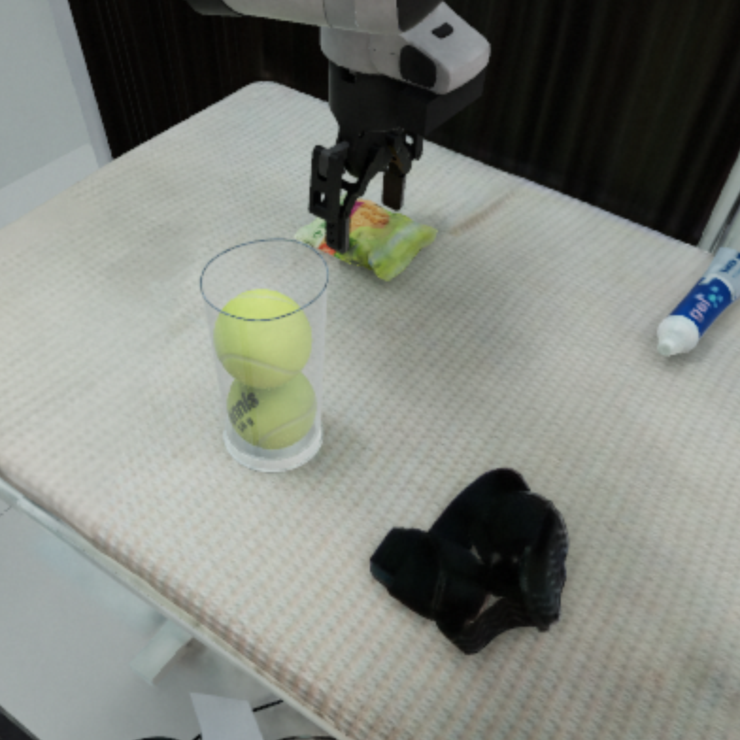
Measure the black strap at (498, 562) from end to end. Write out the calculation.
Actual size ~ 12.3 cm
Edges: (415, 612), (566, 522)
Size in pixels = sqrt((566 - 415)**2 + (612 - 522)**2) = 176 px
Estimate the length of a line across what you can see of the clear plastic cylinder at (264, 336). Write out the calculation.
Actual size ~ 16.6 cm
Edges: (264, 239), (264, 471)
Size in pixels = 471 - 239 = 232 px
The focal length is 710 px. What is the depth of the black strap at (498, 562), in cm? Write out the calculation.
Depth = focal length * actual size / size in pixels = 710 * 12.3 / 176 = 49.6 cm
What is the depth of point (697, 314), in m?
0.623
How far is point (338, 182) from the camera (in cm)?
59.0
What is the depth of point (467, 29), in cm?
53.4
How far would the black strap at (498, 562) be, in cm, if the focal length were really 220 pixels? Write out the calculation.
Depth = focal length * actual size / size in pixels = 220 * 12.3 / 176 = 15.4 cm
